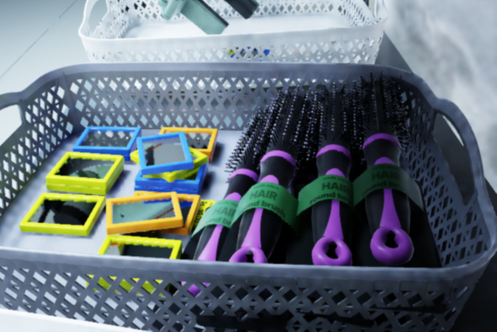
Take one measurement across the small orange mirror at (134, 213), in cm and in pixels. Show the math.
Actual size ~ 5.2 cm
Edges: (106, 217), (180, 209)
Apparent size = sqrt((180 - 106)**2 + (217 - 209)**2) = 74 px
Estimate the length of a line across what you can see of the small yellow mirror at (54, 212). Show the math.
Actual size ~ 5.4 cm
Edges: (28, 211), (98, 216)
Apparent size = sqrt((98 - 28)**2 + (216 - 211)**2) = 70 px
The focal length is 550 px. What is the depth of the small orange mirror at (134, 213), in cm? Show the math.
Depth = focal length * actual size / apparent size = 550 * 5.2 / 74 = 38.6 cm
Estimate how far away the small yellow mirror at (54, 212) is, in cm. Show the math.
Depth = focal length * actual size / apparent size = 550 * 5.4 / 70 = 42.4 cm
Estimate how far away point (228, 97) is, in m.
0.507
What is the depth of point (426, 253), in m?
0.301
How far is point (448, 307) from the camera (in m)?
0.271
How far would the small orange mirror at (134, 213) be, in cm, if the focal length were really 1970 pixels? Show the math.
Depth = focal length * actual size / apparent size = 1970 * 5.2 / 74 = 138.4 cm
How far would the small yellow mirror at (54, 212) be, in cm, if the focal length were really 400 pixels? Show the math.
Depth = focal length * actual size / apparent size = 400 * 5.4 / 70 = 30.9 cm
